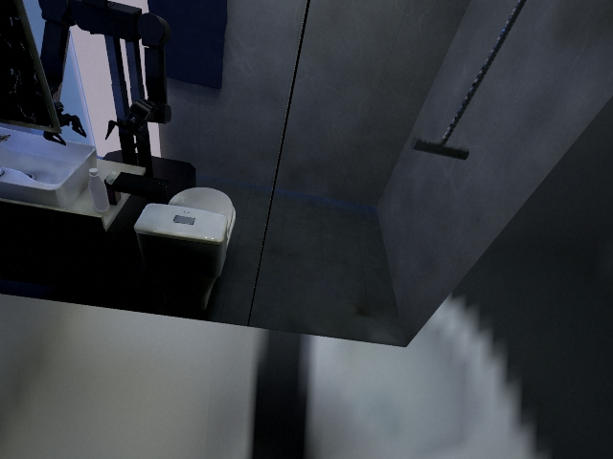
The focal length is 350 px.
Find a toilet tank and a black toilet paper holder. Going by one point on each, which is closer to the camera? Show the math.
Toilet tank: at (165, 253), depth ≈ 157.2 cm
Black toilet paper holder: at (134, 185), depth ≈ 132.0 cm
Compare the depths: 132.0 < 157.2
Closer to the camera: black toilet paper holder
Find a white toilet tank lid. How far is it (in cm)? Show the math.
Position in the image: (206, 230)
Edge pixels: (139, 217), (225, 229)
Apparent size = √((225 - 139)² + (229 - 217)²) = 87 px
Physical size ≈ 37.3 cm
Depth = focal length × physical size / apparent size = 350 × 37.3 / 87 = 150.1 cm
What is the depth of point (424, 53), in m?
2.211
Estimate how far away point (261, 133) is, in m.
2.606
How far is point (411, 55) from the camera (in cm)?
222.4
